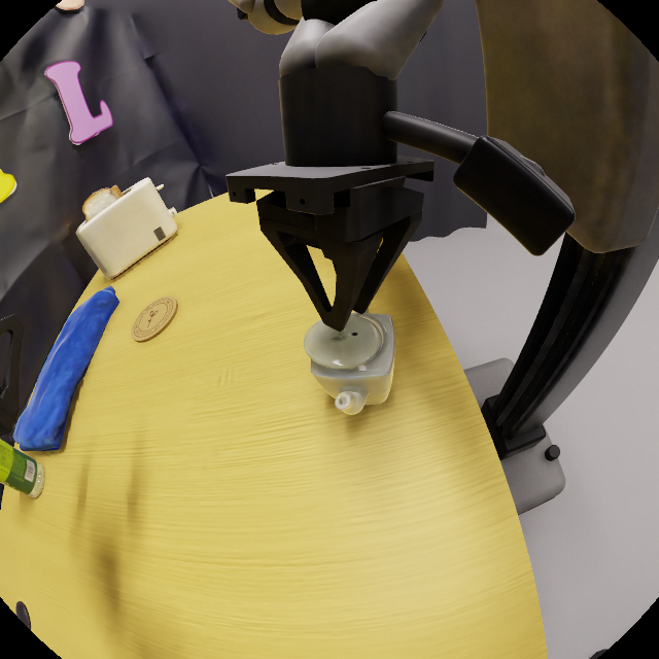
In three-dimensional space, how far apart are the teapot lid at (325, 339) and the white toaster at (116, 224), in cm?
They're about 62.8 cm apart.

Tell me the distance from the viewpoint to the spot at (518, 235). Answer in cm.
Close to 8.0 cm.

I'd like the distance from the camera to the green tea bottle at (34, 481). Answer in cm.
I'd estimate 23.2 cm.

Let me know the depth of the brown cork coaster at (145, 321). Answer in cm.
The depth is 41.7 cm.

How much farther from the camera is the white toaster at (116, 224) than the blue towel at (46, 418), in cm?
About 23.5 cm further away.

